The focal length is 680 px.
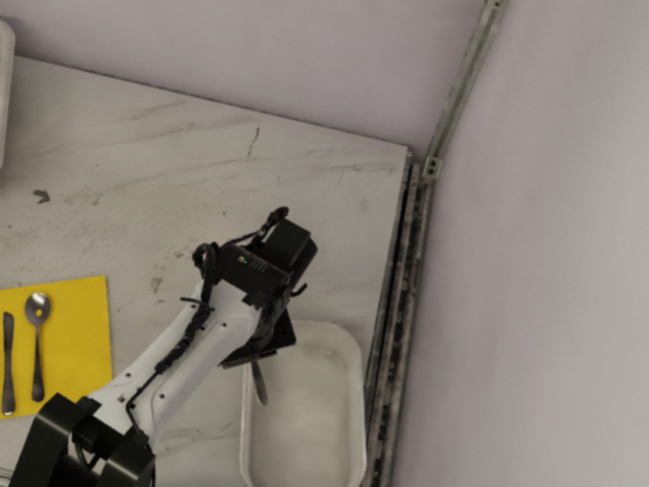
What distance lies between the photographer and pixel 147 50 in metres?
1.25

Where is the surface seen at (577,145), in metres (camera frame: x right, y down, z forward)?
(0.201, -0.078, 0.541)

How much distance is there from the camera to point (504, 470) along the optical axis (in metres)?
0.53

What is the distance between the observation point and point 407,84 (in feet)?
3.91

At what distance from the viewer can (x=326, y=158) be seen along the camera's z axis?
4.092 feet

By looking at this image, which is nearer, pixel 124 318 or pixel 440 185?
pixel 124 318

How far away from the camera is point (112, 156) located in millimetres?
1193

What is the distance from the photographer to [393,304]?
1.15m

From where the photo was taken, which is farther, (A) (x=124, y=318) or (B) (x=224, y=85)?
(B) (x=224, y=85)

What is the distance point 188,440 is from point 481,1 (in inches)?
30.42

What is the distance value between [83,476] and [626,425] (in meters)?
0.40

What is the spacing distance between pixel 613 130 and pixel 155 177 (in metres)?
0.86

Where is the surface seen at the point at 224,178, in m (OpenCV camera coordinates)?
(-0.176, -0.115, 1.198)

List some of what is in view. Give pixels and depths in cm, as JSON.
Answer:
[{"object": "silver utensil", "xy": [38, 393], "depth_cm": 96.2}]

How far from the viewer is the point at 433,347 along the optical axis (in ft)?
3.09

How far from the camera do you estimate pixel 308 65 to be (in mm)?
1200

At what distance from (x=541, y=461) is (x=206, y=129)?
937mm

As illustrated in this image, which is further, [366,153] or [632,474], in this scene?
[366,153]
